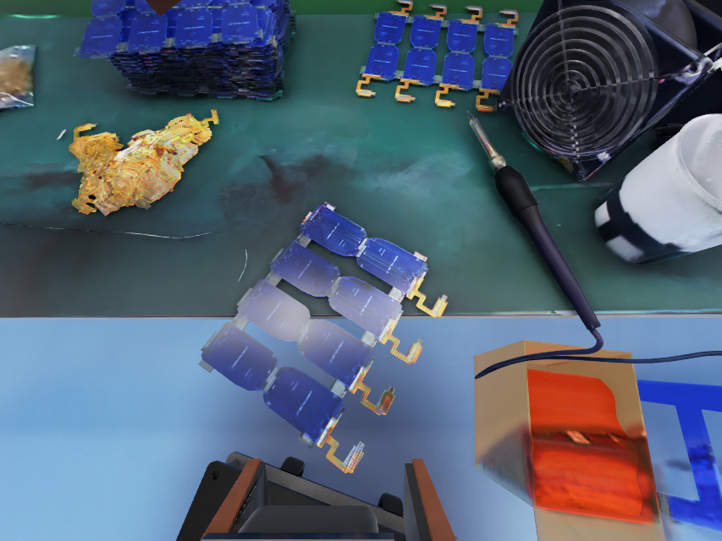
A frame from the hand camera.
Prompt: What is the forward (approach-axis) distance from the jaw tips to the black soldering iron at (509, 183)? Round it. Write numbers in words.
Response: Sixteen centimetres.

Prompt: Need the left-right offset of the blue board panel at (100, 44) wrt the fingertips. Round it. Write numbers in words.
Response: Left twenty-three centimetres.

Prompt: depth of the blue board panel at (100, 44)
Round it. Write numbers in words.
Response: Twenty-nine centimetres.

